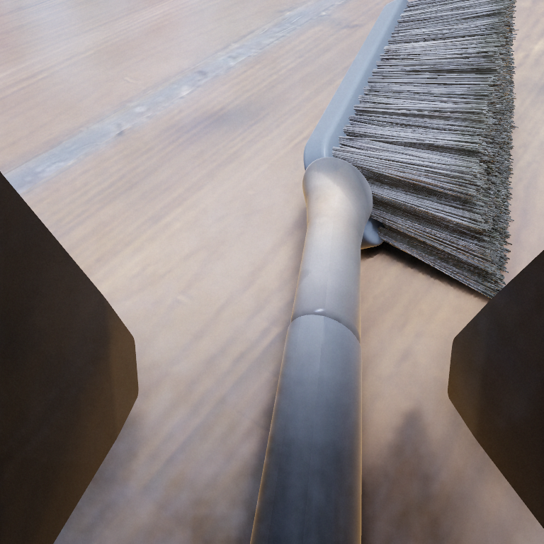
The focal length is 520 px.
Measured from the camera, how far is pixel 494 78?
15.6 cm

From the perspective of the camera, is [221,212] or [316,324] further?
[221,212]

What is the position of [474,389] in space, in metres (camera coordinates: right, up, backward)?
(0.033, -0.019, -0.084)

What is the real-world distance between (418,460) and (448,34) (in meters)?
0.14

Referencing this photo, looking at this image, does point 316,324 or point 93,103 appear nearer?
point 316,324

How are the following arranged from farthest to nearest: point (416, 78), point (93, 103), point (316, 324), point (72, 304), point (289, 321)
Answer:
point (93, 103), point (416, 78), point (289, 321), point (316, 324), point (72, 304)

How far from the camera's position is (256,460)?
0.358ft

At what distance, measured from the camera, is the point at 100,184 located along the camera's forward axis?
0.19m

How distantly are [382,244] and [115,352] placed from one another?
96 millimetres

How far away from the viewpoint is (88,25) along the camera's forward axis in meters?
0.32

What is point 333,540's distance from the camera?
0.07m

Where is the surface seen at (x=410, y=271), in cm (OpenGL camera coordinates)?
(3.9, 0.0, -14.6)

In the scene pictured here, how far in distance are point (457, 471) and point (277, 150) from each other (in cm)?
13.3

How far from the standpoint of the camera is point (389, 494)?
0.10 m

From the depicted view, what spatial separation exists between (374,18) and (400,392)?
0.813ft

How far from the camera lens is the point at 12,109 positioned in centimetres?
24.2

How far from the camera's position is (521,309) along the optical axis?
69mm

